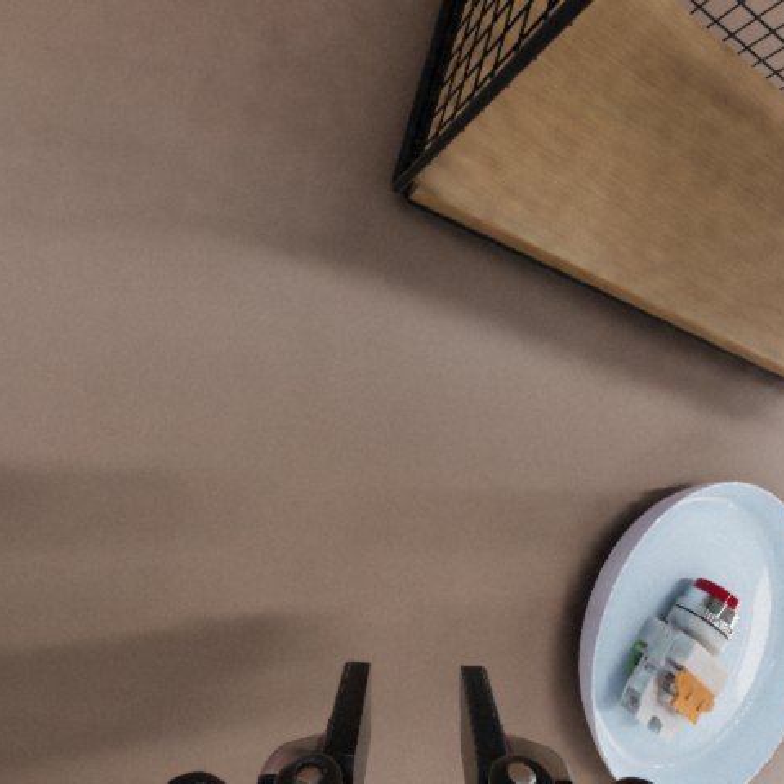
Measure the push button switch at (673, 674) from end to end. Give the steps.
Actual size: about 8.4 cm
Edge pixels: (648, 726), (718, 585)
Size in the image = sqrt((718 - 648)^2 + (726 - 585)^2) = 157 px
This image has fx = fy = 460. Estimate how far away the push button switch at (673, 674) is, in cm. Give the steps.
Depth = focal length * actual size / size in the image = 460 * 8.4 / 157 = 24.6 cm
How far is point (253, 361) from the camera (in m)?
0.18
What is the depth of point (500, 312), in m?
0.23
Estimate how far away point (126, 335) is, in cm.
16.8
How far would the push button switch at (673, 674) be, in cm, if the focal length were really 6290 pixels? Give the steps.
Depth = focal length * actual size / size in the image = 6290 * 8.4 / 157 = 336.5 cm
